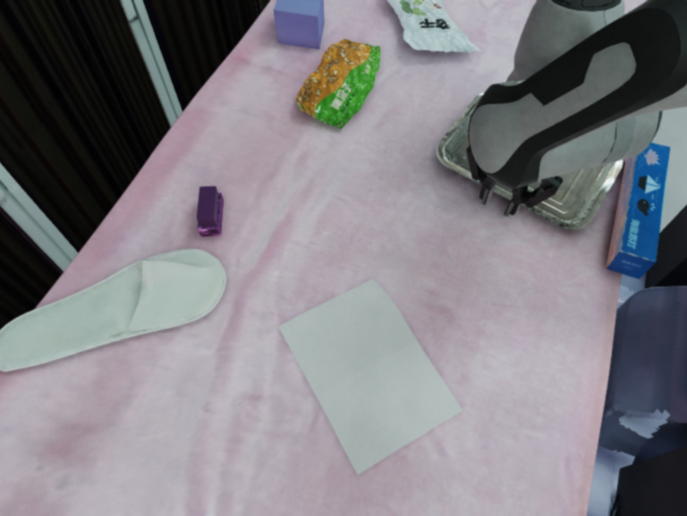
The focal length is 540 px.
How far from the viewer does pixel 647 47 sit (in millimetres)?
332

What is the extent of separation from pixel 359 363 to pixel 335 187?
0.925ft

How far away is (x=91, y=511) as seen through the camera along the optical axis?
61.7 centimetres

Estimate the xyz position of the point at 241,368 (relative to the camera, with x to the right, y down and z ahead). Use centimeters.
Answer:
(-12.9, 14.1, 69.7)

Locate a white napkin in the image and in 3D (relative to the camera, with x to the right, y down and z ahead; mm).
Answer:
(359,389), at (20, 164, 680)

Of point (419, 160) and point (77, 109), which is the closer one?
point (419, 160)

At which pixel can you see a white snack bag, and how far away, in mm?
(441, 32), 966 mm

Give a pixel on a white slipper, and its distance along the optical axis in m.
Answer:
[186,281], 0.730 m

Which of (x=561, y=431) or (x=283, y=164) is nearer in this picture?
(x=561, y=431)

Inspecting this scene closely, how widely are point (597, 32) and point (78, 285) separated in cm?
69.0

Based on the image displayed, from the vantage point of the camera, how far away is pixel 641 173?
78.6 cm

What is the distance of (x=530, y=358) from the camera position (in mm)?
700

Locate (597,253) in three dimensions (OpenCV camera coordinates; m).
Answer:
(0.369, -0.006, 0.776)

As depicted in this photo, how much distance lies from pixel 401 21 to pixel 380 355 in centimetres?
62.9

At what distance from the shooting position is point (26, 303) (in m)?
1.15

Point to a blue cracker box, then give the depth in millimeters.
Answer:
(643, 179), 780 millimeters

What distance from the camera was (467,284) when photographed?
0.75 metres

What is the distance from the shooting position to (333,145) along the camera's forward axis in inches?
34.52

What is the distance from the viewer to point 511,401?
67.3cm

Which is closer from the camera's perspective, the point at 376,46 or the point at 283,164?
the point at 283,164

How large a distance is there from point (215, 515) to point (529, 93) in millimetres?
544
